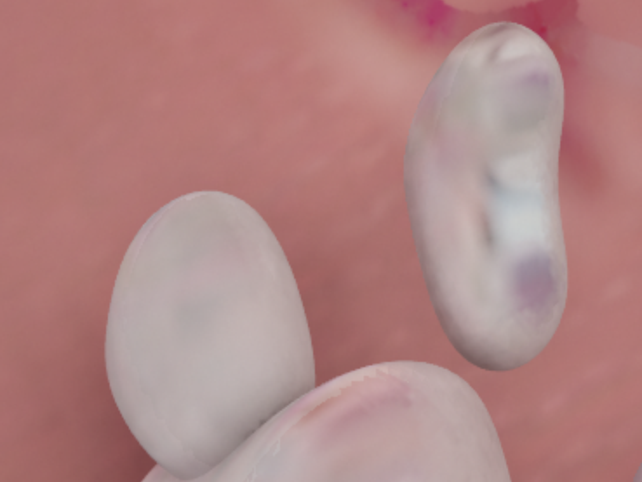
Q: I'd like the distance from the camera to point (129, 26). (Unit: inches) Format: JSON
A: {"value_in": 6}
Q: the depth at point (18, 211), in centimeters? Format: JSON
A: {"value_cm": 13}
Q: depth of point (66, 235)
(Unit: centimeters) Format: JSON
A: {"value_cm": 13}
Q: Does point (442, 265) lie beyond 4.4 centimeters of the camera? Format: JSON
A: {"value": true}
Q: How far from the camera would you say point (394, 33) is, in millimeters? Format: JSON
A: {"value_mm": 149}
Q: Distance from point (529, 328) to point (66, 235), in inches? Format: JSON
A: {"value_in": 3}
